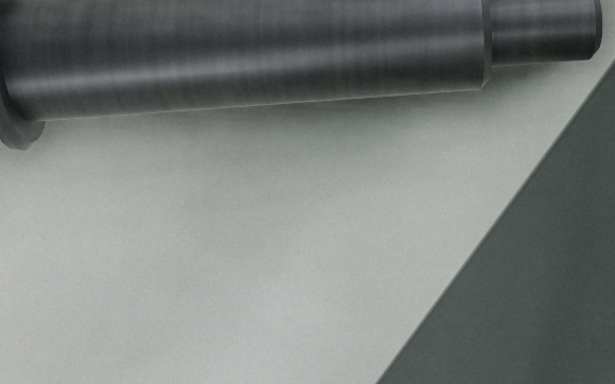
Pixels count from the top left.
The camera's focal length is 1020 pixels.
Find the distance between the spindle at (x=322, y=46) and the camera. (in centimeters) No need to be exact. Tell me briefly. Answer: 9 centimeters from the camera.
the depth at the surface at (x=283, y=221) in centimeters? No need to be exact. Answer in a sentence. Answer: The camera is 11 centimeters from the surface at (x=283, y=221).
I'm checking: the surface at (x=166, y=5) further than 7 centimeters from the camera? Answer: yes
